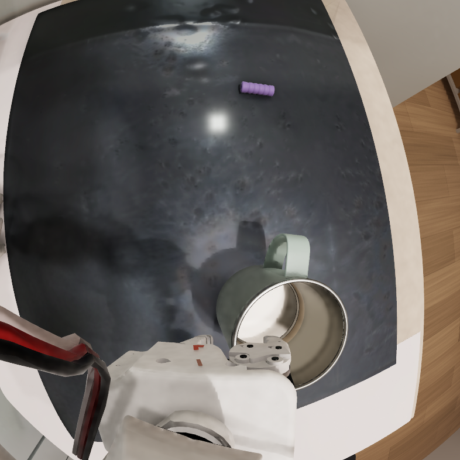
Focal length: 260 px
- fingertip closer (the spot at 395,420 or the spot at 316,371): the spot at 316,371
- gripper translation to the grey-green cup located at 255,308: 1.6 centimeters right, 0.4 centimeters up and 8.6 centimeters forward
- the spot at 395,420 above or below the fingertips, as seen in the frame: below
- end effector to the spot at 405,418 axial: 17.6 centimeters
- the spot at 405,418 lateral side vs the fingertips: right
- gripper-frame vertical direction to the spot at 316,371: down
